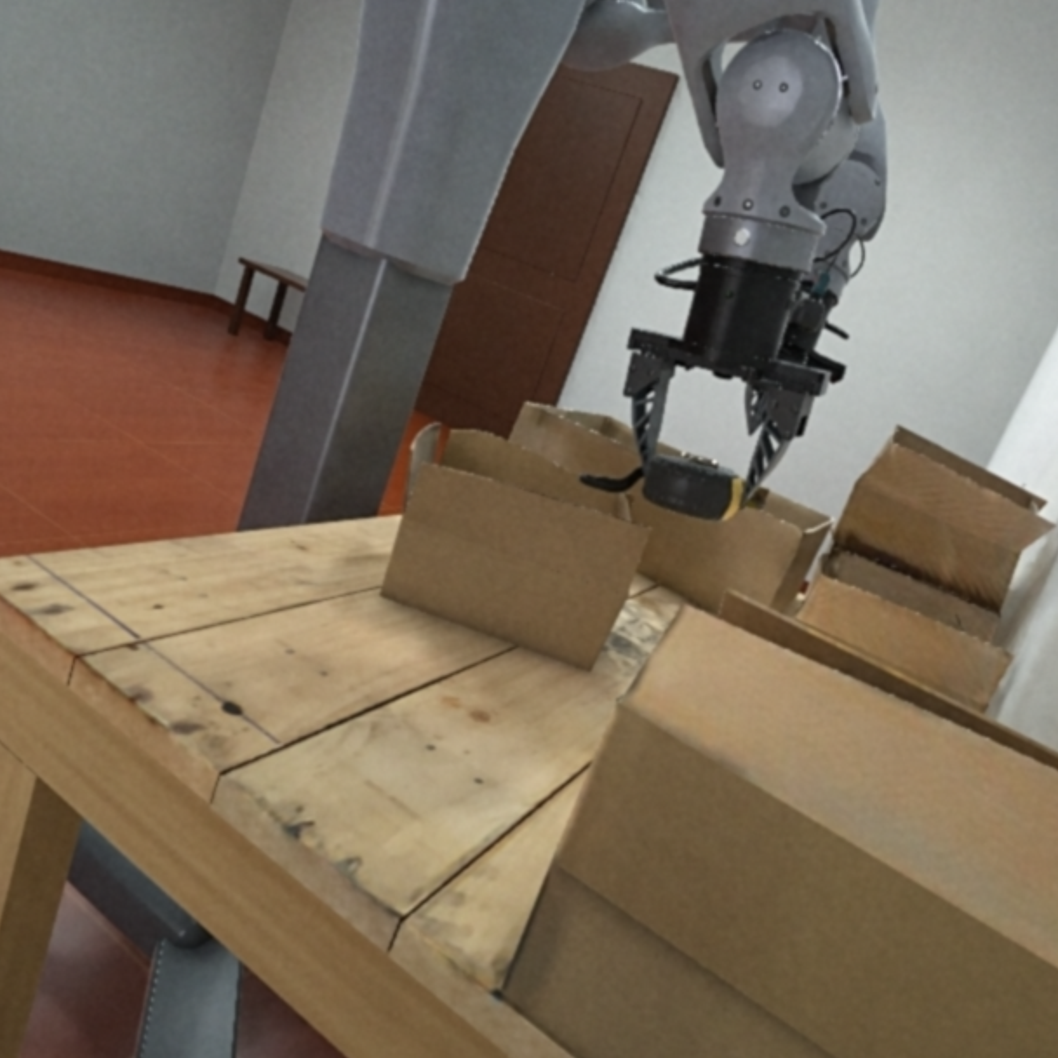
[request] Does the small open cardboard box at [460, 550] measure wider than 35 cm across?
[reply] No.
